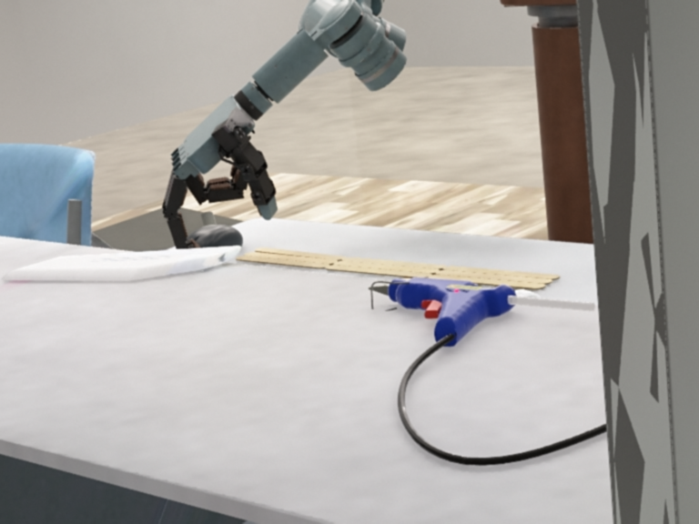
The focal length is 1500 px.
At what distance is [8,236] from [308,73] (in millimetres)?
981

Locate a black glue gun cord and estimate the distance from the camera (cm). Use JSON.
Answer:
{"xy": [453, 457], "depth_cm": 92.1}

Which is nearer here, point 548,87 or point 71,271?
point 71,271

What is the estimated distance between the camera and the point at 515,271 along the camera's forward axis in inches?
67.30

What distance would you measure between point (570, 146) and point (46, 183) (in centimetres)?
97.3

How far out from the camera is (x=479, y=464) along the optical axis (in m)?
0.913

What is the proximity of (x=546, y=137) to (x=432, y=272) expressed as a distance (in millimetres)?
405

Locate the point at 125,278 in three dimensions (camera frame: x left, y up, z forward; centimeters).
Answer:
(21.7, -1.6, 144.5)

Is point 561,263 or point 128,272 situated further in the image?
point 561,263

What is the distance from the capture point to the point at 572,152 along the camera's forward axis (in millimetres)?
2030

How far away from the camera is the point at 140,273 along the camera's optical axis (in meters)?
1.443

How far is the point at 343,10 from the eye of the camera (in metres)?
1.823

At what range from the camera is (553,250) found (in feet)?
5.876

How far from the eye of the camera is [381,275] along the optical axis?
1768 millimetres

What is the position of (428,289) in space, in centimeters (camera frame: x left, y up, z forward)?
(-6.4, -2.3, 122.8)

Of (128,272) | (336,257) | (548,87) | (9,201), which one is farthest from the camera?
(9,201)

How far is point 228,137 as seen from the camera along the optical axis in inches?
70.24

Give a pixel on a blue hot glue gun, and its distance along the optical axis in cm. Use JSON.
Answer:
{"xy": [473, 307], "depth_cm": 117.4}

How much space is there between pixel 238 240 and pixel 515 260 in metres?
0.395
